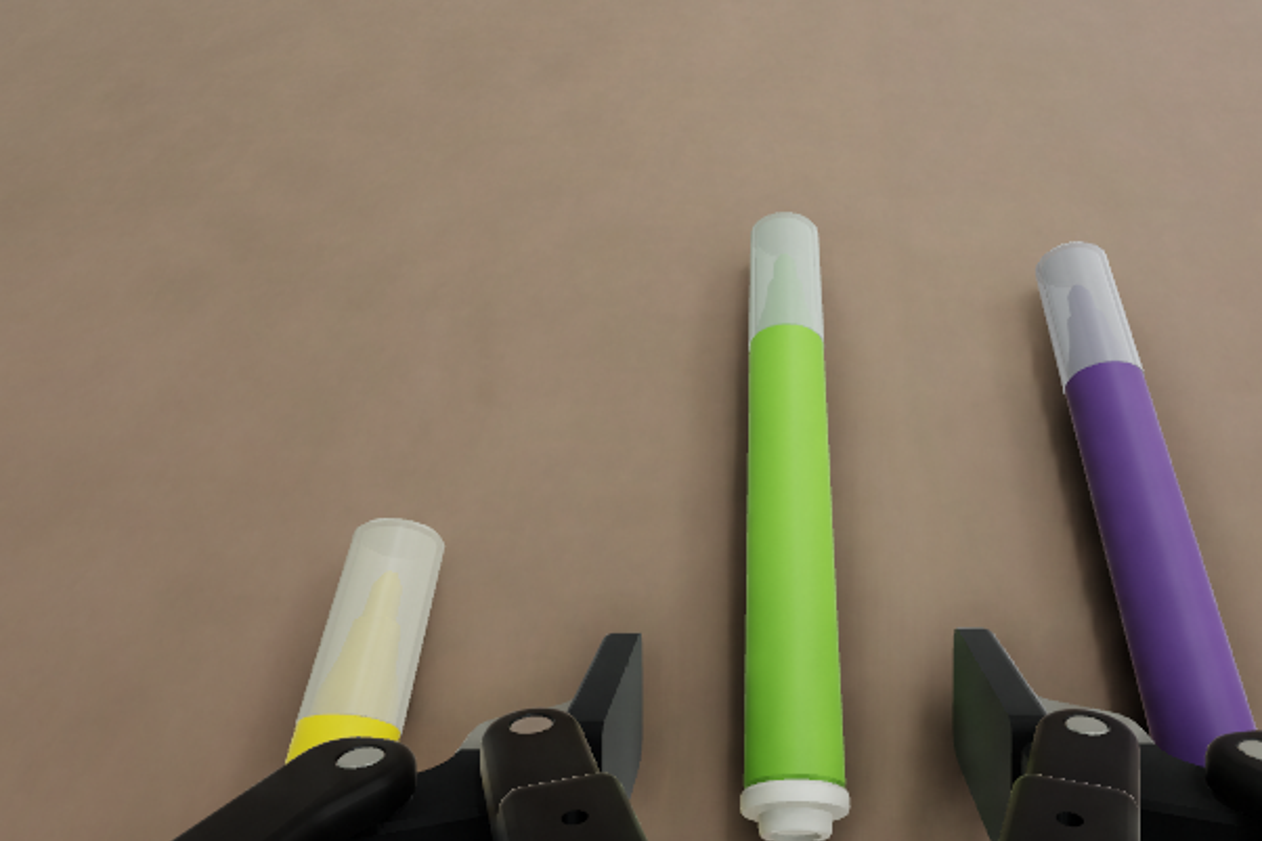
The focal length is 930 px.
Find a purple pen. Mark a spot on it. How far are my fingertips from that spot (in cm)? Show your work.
Where the fingertips would meet: at (797, 678), depth: about 16.1 cm
Purple pen: at (1185, 644), depth: about 15.2 cm
Forward = object depth - fingertip depth = 15.2 - 16.1 = -0.9 cm
Right of the fingertips: about 6.3 cm
Down from the fingertips: about -0.9 cm
Straight-line distance = sqrt(forward^2 + right^2 + down^2) = sqrt((-0.9)^2 + 6.3^2 + (-0.9)^2) = 6.4 cm
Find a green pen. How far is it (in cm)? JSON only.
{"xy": [793, 393], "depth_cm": 18.4}
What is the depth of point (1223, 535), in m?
0.18
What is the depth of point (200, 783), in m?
0.15
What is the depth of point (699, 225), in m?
0.24
